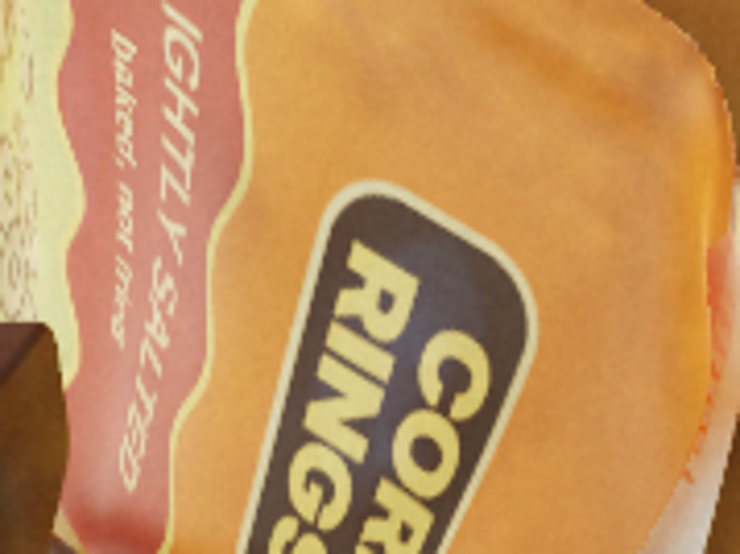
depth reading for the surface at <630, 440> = 14 cm.
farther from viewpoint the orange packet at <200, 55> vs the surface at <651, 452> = The orange packet at <200, 55>.
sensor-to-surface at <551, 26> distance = 12 cm.
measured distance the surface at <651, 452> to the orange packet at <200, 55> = 5 cm.
